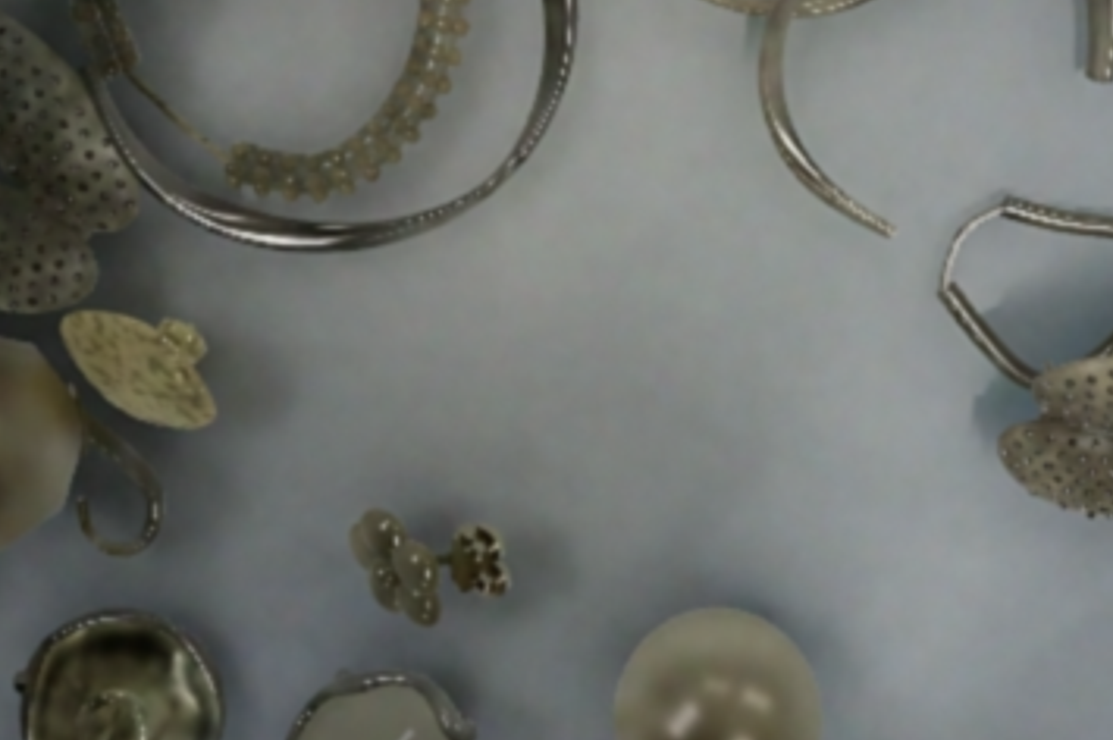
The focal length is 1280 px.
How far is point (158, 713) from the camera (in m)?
0.129
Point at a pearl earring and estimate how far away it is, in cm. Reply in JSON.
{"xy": [703, 716], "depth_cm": 11.3}
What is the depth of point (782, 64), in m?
0.108
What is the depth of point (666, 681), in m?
0.116
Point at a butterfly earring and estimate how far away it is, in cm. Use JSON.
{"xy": [86, 174], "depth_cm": 10.9}
